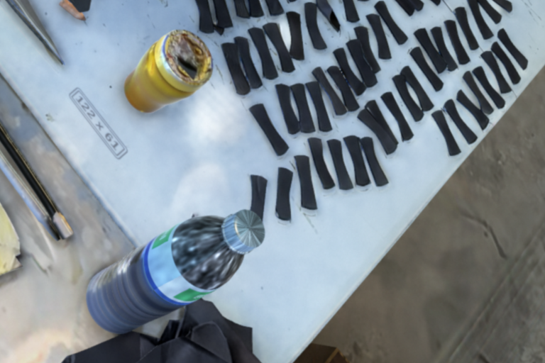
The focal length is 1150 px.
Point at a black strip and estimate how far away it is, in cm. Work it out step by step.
Location: (389, 99)
Edges: (385, 92), (409, 139)
Size in pixels = sqrt((409 - 385)**2 + (139 - 92)**2) = 53 px
Physical size ~ 6.1 cm
Distance = focal length * physical size / size in pixels = 1150 * 6.1 / 53 = 132.4 cm
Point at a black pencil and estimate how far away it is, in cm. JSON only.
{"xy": [57, 222], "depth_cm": 100.9}
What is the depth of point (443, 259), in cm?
217.6
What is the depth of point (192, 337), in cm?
102.3
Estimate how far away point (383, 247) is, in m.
1.263
